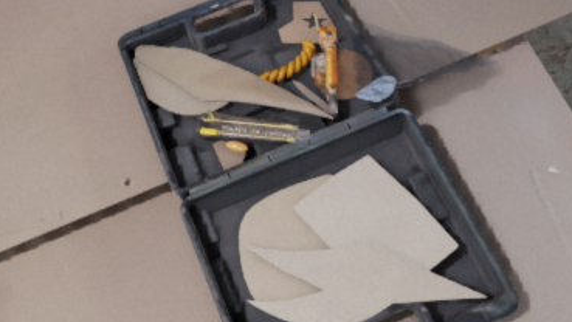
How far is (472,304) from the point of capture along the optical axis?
68.5 centimetres

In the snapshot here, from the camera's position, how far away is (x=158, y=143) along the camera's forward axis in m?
0.749

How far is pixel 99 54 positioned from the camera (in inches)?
34.85

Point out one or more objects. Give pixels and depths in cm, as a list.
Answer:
- rectangular cardboard scrap [357,219]: 70.4 cm
- pale teardrop-shaped panel [196,68]: 81.2 cm

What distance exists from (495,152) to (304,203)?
28.0cm

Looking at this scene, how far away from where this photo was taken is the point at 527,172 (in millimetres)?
768

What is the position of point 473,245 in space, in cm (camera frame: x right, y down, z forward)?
(23.0, 10.4, 69.9)

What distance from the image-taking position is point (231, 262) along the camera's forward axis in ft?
2.341

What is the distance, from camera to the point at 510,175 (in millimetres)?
768

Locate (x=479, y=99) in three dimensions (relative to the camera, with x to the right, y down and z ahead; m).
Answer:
(0.279, -0.088, 0.826)

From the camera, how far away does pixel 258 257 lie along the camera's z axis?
69.4cm

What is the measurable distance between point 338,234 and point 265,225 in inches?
3.64

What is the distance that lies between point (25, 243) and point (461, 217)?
0.588 metres

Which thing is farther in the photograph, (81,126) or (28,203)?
(81,126)

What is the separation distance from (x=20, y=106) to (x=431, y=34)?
2.064 ft

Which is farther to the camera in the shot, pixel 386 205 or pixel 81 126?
pixel 81 126

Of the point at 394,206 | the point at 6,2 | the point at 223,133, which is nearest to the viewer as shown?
the point at 394,206

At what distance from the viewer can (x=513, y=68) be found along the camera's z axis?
846mm
